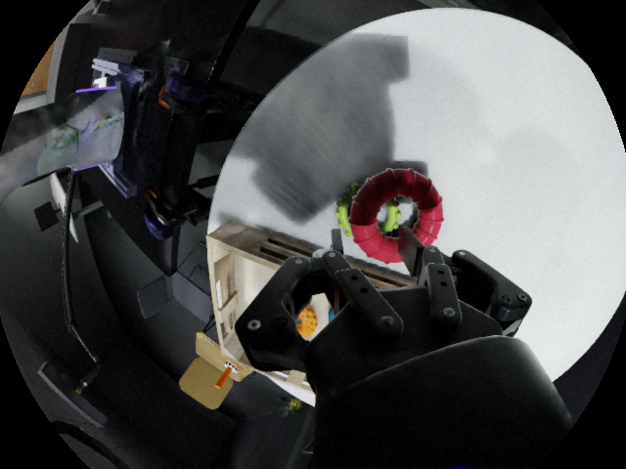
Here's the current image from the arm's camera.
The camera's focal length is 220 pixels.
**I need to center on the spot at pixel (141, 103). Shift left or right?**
left

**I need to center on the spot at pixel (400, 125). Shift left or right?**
right

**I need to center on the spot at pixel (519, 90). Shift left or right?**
right

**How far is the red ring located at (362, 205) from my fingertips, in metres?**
0.031 m

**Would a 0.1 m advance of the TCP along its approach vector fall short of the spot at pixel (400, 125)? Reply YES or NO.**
NO

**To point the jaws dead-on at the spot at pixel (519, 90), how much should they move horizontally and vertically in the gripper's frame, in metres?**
0.162 m to the right, 0.155 m up

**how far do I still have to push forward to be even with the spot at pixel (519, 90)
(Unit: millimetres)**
27 mm

